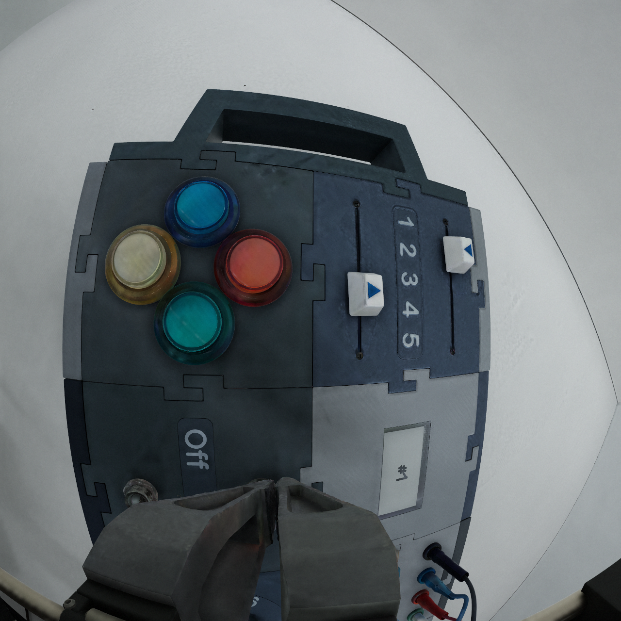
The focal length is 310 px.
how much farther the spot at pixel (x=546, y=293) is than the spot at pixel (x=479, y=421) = 0.155 meters
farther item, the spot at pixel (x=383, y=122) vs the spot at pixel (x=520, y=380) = the spot at pixel (x=520, y=380)
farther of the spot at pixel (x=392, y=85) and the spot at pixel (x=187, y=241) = the spot at pixel (x=392, y=85)
